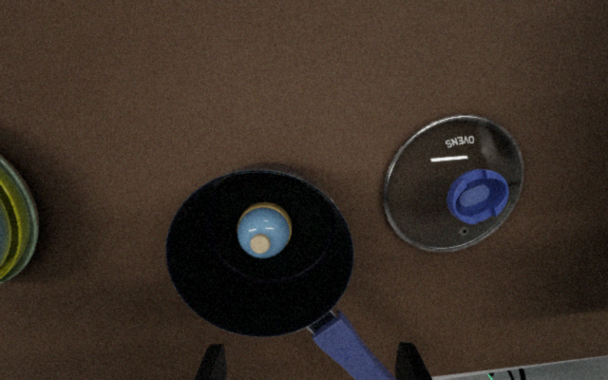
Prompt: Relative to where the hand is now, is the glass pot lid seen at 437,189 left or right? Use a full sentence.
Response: To bring the tool in line with the glass pot lid, nudge it right.

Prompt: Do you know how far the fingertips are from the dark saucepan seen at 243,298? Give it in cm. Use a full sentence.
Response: The straight-line distance between the gripper tips and the dark saucepan seen at 243,298 is 17.1 cm.

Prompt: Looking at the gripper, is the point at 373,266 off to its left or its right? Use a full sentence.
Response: To grasp the point at 373,266, the jaws have to slide right.

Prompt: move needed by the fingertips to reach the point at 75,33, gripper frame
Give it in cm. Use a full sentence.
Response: Seen from the gripper's frame, the fingertips reach the point at 75,33 by moving 23.5 cm to the left, 19.4 cm up and 17.1 cm forward.

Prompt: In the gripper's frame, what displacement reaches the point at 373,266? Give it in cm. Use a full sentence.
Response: Measured from the fingertips in gripper coordinates, the point at 373,266 lies 9.2 cm to the right, 8.0 cm down and 17.2 cm forward.

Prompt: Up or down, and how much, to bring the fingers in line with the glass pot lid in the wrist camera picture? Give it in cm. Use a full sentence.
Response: For the arm to point straight at the glass pot lid, its up/down shift in the gripper's own frame is 3.5 cm up.

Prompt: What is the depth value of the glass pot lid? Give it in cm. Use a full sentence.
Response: By my estimate, the glass pot lid is 25.1 cm from the camera.

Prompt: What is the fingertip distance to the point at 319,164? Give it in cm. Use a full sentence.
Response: The point at 319,164 sits 18.5 cm from the gripper's fingertips.

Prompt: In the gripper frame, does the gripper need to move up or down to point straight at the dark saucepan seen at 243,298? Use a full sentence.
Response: To aim directly at the dark saucepan seen at 243,298, the end effector must shift, in its own frame, down.

